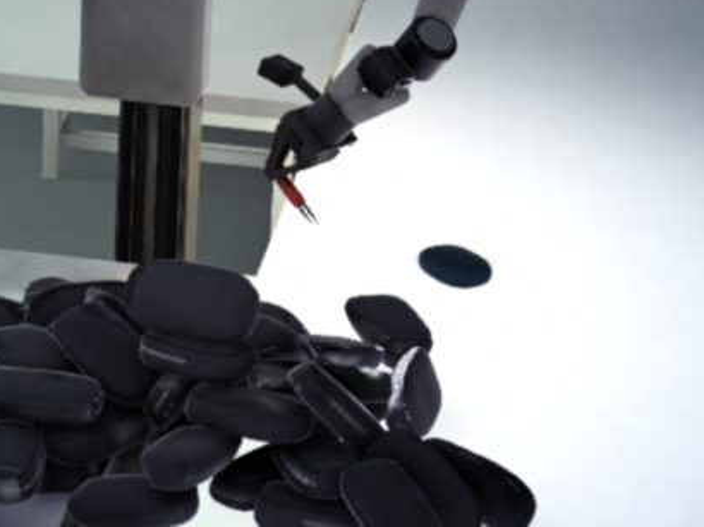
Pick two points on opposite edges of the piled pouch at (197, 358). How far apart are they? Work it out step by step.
True span ≈ 13.5 cm
Endpoints: (139, 353), (255, 363)
Span in the image = √((255 − 139)² + (363 − 353)²) = 116 px
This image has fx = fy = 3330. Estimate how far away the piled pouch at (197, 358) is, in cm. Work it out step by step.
Depth = focal length × true span / span in the image = 3330 × 13.5 / 116 = 387.5 cm
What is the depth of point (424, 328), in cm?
397.3
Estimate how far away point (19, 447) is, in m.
3.60
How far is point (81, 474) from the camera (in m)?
3.67
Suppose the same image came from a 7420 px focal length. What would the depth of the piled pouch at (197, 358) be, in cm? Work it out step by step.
Depth = focal length × true span / span in the image = 7420 × 13.5 / 116 = 863.5 cm
